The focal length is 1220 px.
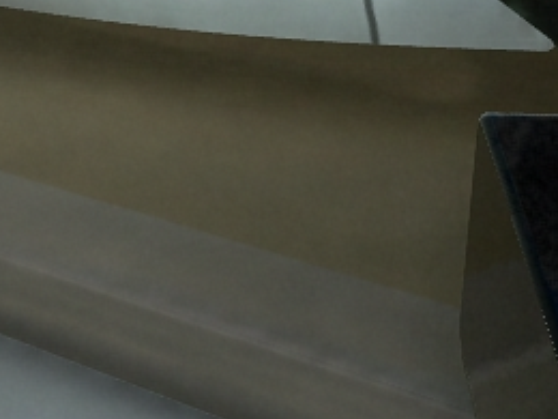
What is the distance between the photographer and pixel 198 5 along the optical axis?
0.16 metres

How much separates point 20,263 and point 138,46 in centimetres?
4.9

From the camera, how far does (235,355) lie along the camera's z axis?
0.13m

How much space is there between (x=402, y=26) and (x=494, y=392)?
0.235 feet

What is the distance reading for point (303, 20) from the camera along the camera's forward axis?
0.498 feet

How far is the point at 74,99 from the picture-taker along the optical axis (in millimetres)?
168

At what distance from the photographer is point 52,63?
177mm

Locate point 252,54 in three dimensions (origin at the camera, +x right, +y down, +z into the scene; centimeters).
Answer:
(-0.4, -2.2, 17.4)

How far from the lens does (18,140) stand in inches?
6.34

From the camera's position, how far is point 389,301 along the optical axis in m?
0.13

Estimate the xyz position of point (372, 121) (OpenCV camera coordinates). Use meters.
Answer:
(0.012, -0.011, 0.158)

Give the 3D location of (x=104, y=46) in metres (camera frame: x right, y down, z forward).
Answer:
(-0.026, -0.024, 0.180)

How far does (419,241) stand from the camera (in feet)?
0.45

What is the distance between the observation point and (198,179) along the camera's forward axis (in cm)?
15.0
